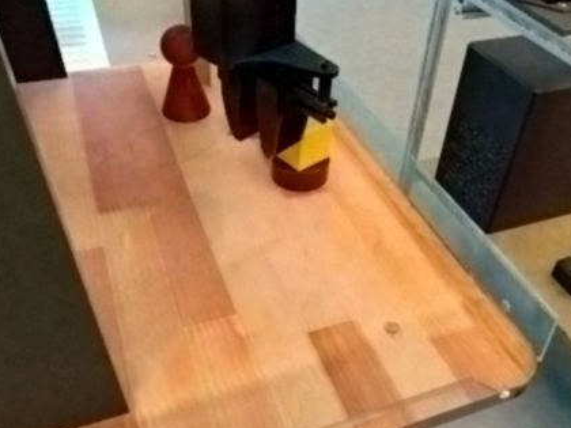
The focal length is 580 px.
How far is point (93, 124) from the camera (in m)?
0.446
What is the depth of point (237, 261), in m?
0.340
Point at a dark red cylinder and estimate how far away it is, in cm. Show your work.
Pixel: (310, 181)
Edge pixels: (270, 173), (329, 173)
Size in pixels = 329 − 270 = 59 px
True size ≈ 4.0 cm
Depth = focal length × true size / size in pixels = 580 × 4.0 / 59 = 39.3 cm
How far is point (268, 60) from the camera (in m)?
0.280
